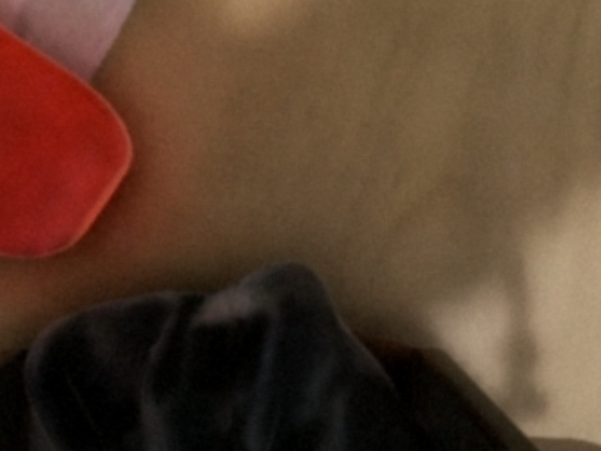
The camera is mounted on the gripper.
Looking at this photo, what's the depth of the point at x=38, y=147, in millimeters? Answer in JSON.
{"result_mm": 70}
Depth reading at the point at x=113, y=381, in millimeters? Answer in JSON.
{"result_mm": 74}
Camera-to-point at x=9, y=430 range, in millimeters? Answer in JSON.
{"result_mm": 81}
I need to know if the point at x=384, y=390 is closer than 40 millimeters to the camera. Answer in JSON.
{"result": false}
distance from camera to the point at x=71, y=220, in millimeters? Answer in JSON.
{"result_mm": 75}
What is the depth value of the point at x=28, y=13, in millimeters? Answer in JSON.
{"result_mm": 85}
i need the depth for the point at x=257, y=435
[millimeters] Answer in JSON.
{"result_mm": 74}
